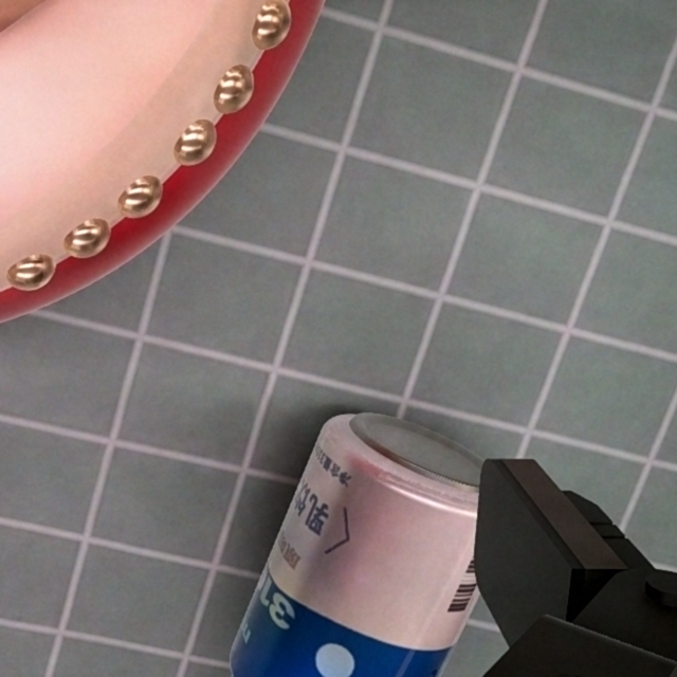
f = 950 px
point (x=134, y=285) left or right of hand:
left
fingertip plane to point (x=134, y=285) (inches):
7
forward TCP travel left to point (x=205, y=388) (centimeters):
17
